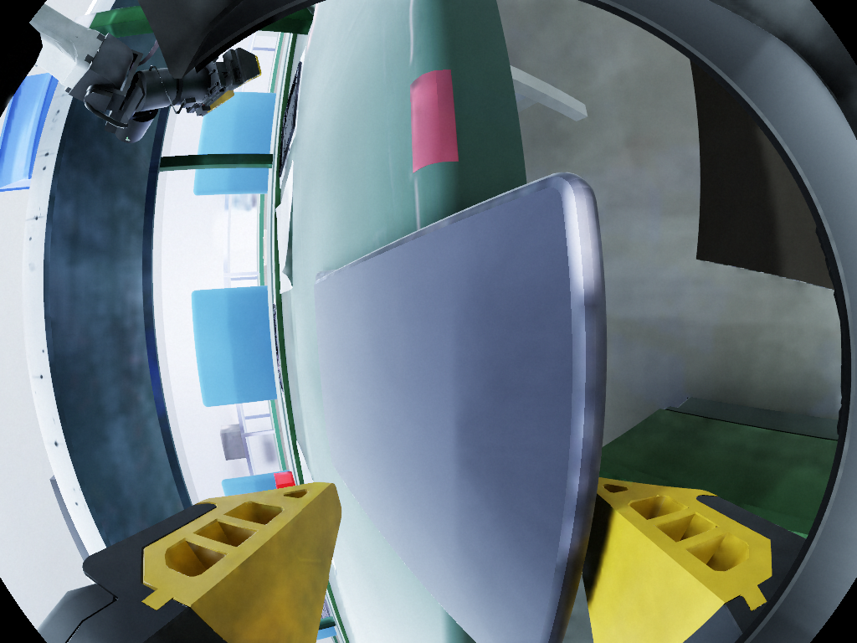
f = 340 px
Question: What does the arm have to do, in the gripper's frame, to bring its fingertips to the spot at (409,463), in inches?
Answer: 0.6 in to the left; 0.6 in down; 1.3 in forward

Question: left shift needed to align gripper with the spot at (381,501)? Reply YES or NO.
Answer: YES

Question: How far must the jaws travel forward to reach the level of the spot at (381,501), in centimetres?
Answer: 5.6 cm

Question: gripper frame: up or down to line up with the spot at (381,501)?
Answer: down

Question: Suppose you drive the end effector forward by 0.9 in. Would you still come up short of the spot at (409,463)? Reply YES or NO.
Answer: YES

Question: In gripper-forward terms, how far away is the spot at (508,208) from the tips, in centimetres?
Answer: 0.5 cm

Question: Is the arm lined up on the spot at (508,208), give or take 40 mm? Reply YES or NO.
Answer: NO

